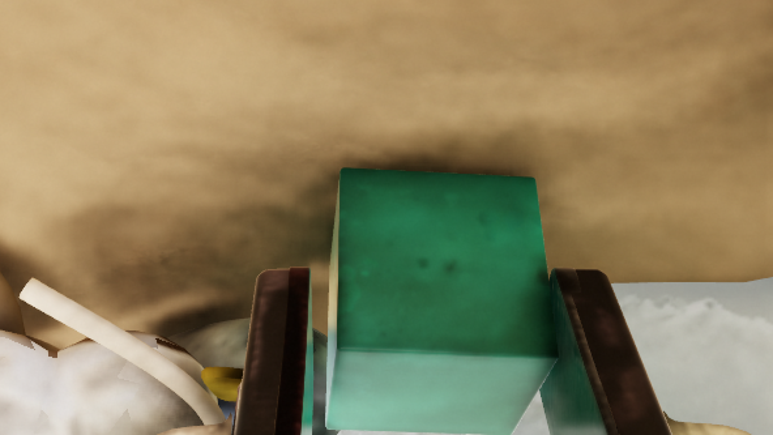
(1) Which direction, left or right, aligns the end effector with the spot at pixel x=88, y=122? Use a full sentence.
Solution: With the gripper as reference, the spot at pixel x=88, y=122 sits to the left.
(2) Which way and how far, horizontally and vertically, to line the fingers up with the spot at pixel x=519, y=123, in cm? Use a full sentence.
Solution: The alignment correction needed for the spot at pixel x=519, y=123 in the gripper frame is 1.2cm to the right and 2.4cm up.
(3) In the end effector frame, what up/down move lines me up with the spot at pixel x=88, y=122, in cm? Use a full sentence.
Solution: Measured in the wrist cam image, the spot at pixel x=88, y=122's vertical distance from the end effector's aim line is 2.6cm up.
